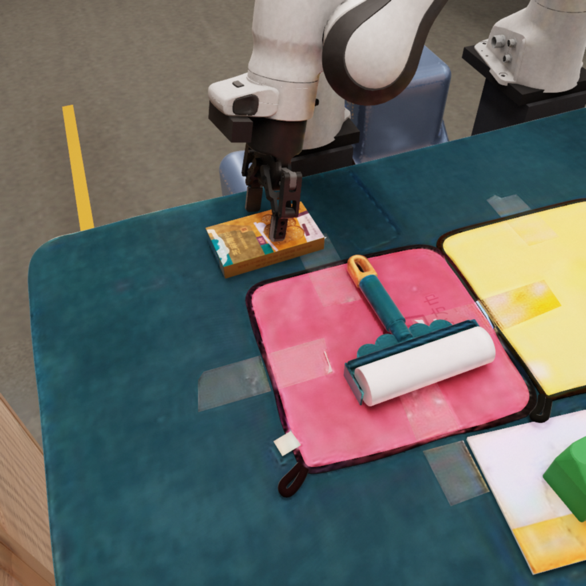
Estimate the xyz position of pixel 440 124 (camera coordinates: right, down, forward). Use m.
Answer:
(0.311, -0.355, 1.209)

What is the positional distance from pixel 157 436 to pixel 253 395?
11.6 cm

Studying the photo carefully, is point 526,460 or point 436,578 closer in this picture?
point 436,578

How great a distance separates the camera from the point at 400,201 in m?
0.90

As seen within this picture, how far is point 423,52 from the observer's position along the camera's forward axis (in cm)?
115.5

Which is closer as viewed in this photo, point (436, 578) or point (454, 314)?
point (436, 578)

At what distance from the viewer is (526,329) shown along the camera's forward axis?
72.4 cm

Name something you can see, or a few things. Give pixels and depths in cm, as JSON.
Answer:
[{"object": "white lint roller", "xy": [419, 351], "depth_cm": 64.6}, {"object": "yellow towel", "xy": [542, 300], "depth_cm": 75.5}]

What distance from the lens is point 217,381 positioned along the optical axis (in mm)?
681

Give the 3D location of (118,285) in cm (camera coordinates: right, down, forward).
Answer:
(-23.8, -1.0, 78.5)

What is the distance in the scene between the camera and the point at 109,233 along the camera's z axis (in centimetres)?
85.4

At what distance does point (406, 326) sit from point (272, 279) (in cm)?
19.7

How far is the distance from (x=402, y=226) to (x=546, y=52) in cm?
48.0

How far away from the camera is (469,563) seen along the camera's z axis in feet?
1.79

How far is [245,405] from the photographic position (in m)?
0.66

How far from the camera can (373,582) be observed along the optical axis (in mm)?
534

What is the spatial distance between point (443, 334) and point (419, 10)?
354 millimetres

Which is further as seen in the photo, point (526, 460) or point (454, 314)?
point (454, 314)
